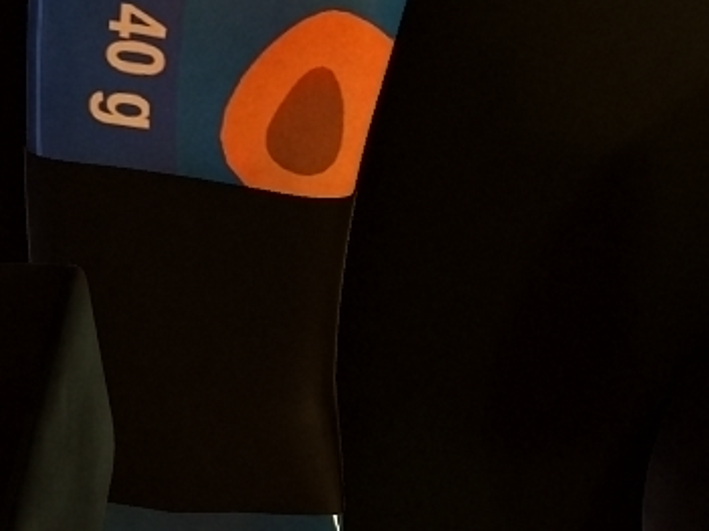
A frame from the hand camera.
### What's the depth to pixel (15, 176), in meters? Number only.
0.253

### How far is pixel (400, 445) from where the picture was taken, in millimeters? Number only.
282

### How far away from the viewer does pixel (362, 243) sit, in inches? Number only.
10.2

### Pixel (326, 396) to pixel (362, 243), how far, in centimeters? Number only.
2.2

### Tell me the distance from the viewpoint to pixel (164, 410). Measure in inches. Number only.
10.2

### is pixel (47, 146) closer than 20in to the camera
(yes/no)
Yes

